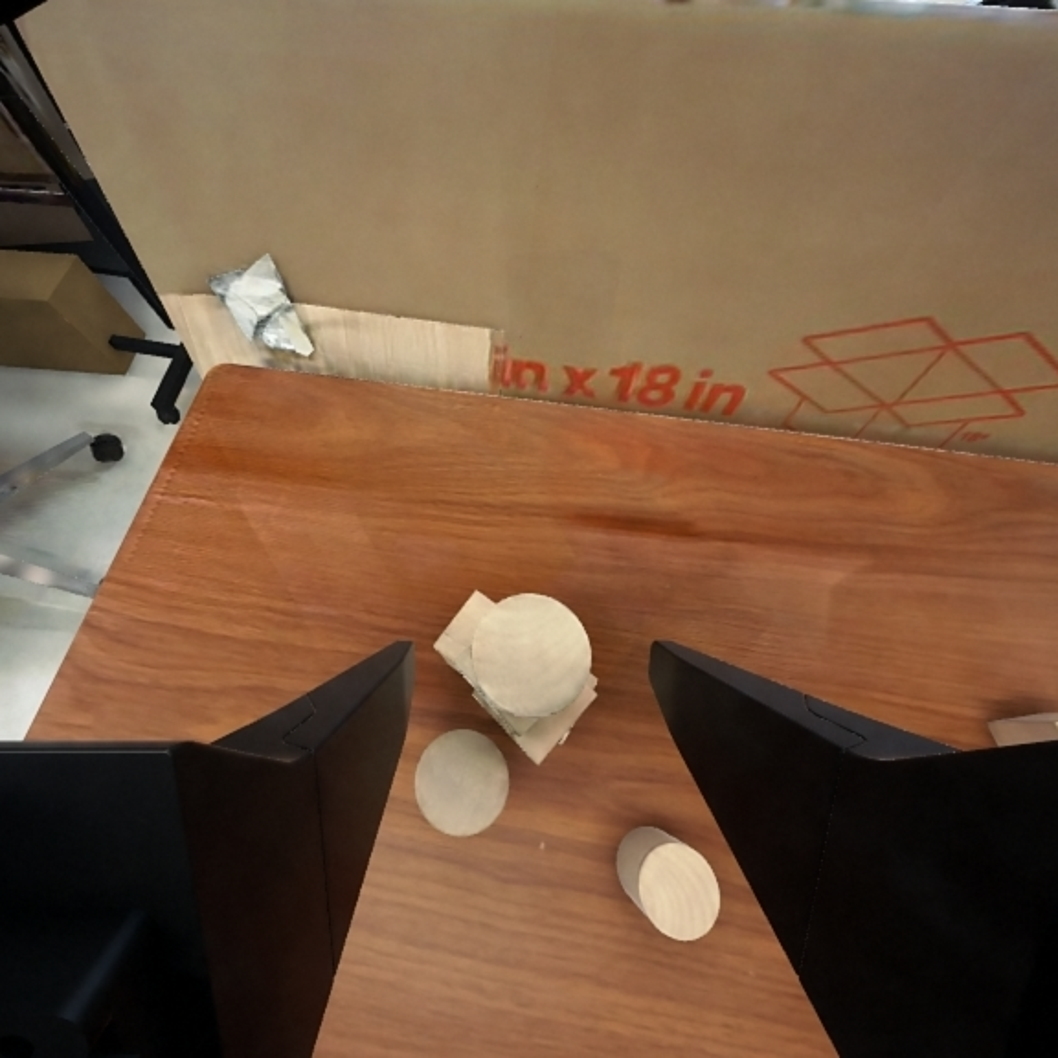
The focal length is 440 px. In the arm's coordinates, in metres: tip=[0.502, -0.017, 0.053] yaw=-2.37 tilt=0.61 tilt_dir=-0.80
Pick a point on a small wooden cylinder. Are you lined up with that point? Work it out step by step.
Small wooden cylinder: pixel (665, 886)
Where the gripper would land if lowered straight down: (522, 672)
Offset right in the image: about 0.053 m
Offset up in the image: about -0.069 m
Image right, in the arm's axes = (cos(yaw), sin(yaw)) = (cos(-2.37), sin(-2.37)) = (-0.717, -0.697)
Image up, in the arm's axes = (-sin(yaw), cos(yaw)) = (0.697, -0.717)
Move = offset right * image right + offset up * image up = 0.053 * (-0.717, -0.697) + (-0.069) * (0.697, -0.717) = (-0.086, 0.013) m
Goal = tip + move = (0.502, -0.017) + (-0.086, 0.013) = (0.416, -0.004) m
Distance to move = sqrt((-0.086)^2 + 0.013^2) = 0.087 m
Lined up (within 0.02 m)? 0.087 >= 0.02, so no
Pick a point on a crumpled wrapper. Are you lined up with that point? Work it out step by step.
Crumpled wrapper: pixel (250, 292)
Where the gripper would land if lowered straight down: (522, 672)
Offset right in the image: about -0.154 m
Offset up in the image: about 0.227 m
Image right, in the arm's axes = (cos(yaw), sin(yaw)) = (cos(-2.37), sin(-2.37)) = (-0.717, -0.697)
Image up, in the arm's axes = (-sin(yaw), cos(yaw)) = (0.697, -0.717)
Move = offset right * image right + offset up * image up = -0.154 * (-0.717, -0.697) + 0.227 * (0.697, -0.717) = (0.269, -0.055) m
Goal = tip + move = (0.502, -0.017) + (0.269, -0.055) = (0.771, -0.072) m
Distance to move = sqrt(0.269^2 + (-0.055)^2) = 0.275 m
Lined up (within 0.02 m)? 0.275 >= 0.02, so no
